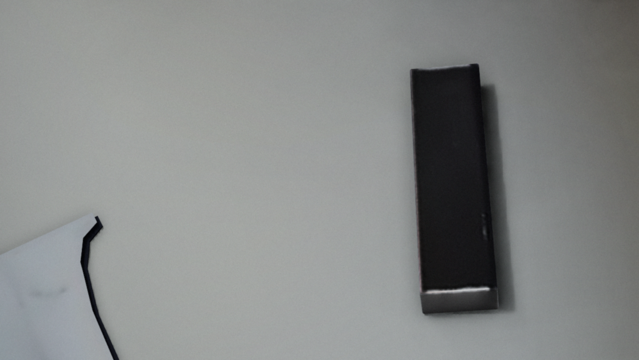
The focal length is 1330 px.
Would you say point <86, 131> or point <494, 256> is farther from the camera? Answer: point <86, 131>
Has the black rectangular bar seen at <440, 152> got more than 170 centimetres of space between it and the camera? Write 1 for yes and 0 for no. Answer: 0
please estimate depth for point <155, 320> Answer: approximately 74.5 centimetres
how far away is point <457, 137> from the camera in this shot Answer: approximately 76.1 centimetres
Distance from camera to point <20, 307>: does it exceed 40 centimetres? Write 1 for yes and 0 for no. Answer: 1
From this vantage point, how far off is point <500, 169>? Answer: approximately 77.1 centimetres
